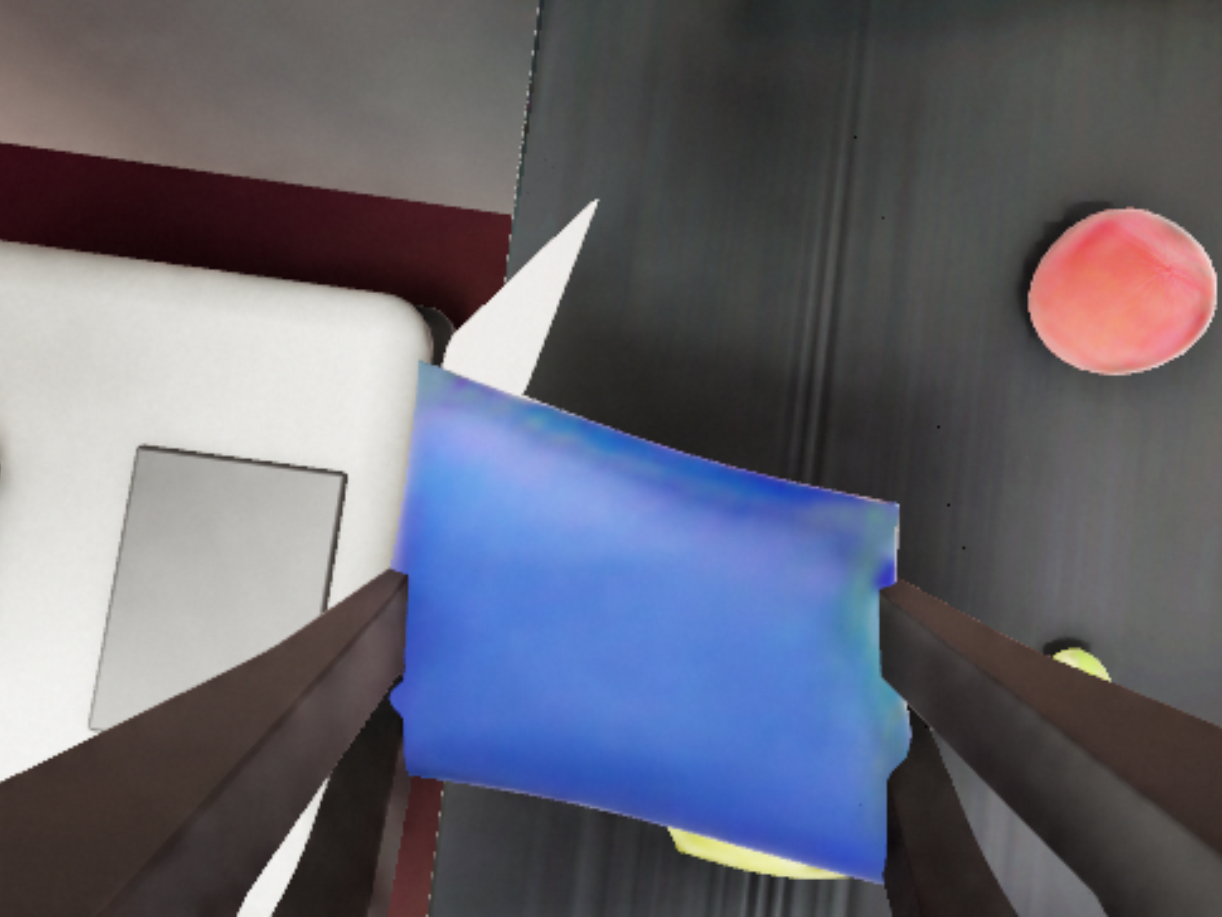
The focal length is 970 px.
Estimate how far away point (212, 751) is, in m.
0.066
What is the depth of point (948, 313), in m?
0.209
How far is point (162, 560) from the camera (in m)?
0.672
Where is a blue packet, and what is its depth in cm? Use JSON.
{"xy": [611, 656], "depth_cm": 10.6}
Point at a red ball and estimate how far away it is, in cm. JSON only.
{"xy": [1137, 258], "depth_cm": 18.3}
